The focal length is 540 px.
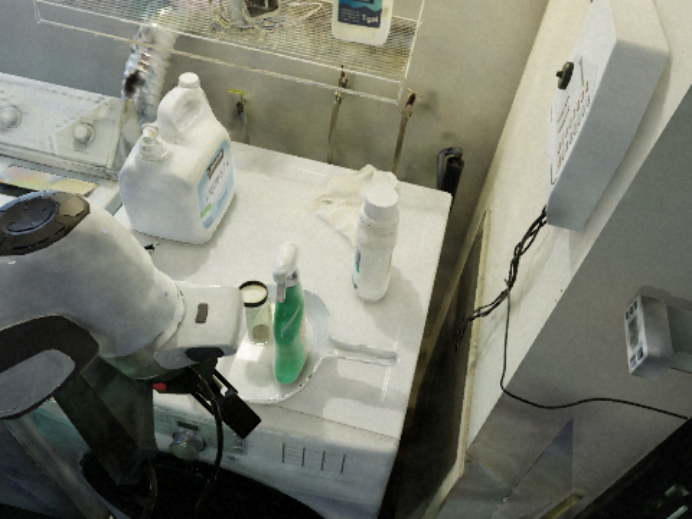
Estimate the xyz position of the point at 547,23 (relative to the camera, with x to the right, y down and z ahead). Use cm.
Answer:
(44.0, -51.6, 114.7)

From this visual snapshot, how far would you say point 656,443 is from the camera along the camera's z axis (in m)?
0.737

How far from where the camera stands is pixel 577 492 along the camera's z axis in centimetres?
88.7

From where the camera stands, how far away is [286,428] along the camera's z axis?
0.868m

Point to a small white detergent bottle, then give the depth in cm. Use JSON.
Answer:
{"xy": [375, 265], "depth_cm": 98.9}

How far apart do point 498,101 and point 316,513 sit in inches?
42.74

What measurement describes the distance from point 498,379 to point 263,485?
472 mm

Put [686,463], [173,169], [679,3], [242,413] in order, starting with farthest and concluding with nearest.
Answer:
1. [173,169]
2. [686,463]
3. [242,413]
4. [679,3]

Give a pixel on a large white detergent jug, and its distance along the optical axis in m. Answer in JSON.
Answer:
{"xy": [167, 211], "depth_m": 1.056}

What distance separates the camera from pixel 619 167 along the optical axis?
1.618 ft

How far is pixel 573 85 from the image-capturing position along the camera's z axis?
1.799 feet

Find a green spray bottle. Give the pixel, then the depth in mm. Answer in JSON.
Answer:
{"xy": [290, 348], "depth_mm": 859}

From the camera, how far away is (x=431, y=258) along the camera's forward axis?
1.142 metres

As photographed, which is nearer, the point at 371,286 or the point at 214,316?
the point at 214,316

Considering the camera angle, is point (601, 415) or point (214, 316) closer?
point (214, 316)

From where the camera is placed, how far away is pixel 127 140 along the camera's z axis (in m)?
1.352

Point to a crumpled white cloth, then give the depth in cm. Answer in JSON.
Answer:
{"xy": [345, 185], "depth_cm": 123.9}

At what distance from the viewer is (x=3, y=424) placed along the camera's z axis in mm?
1208

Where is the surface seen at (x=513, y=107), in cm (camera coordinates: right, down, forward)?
(43.3, -39.2, 135.8)

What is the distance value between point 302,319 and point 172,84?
106.3 cm

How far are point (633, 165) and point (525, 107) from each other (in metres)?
0.763
